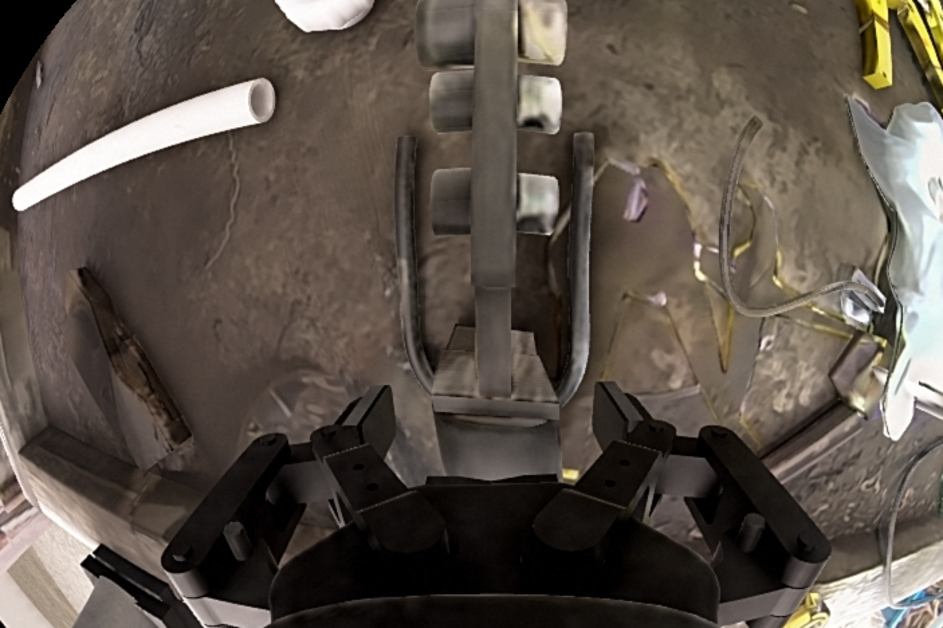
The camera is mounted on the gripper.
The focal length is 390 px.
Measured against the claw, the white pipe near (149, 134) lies left.
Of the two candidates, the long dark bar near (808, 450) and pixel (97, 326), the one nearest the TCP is the long dark bar.
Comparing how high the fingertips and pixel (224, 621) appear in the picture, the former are higher.
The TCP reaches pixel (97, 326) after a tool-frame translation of 38.0 cm left, 2.9 cm up and 9.4 cm forward.
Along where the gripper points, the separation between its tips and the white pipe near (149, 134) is 8.5 cm.
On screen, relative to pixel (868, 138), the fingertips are lower.
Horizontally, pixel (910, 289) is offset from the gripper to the right.
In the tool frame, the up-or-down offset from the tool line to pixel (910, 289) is 6.1 cm up.
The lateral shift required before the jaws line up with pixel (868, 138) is 29.2 cm right.
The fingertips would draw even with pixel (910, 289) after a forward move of 3.4 cm.
